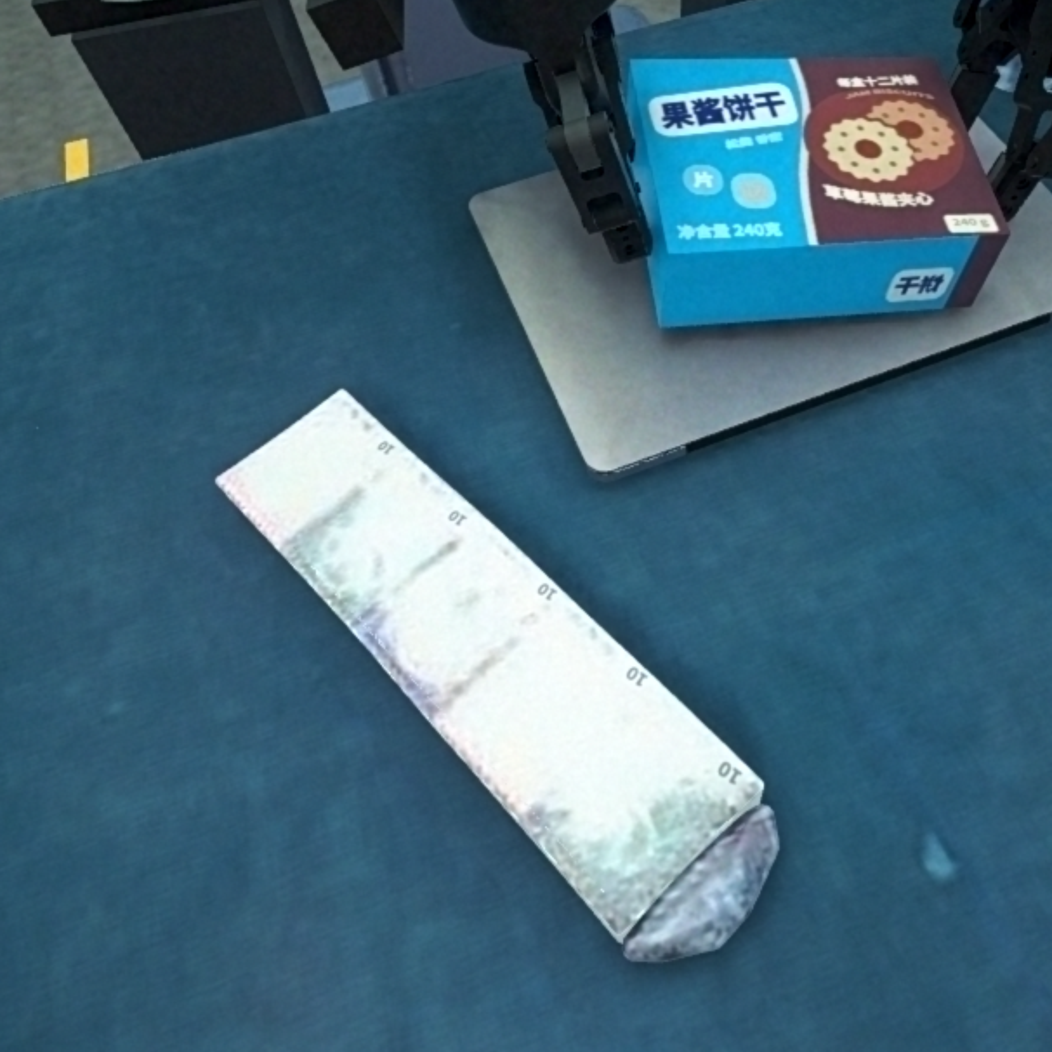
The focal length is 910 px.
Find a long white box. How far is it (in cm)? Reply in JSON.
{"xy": [670, 856], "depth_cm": 33.4}
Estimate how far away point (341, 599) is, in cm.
39.4
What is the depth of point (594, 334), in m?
0.474
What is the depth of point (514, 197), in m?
0.530
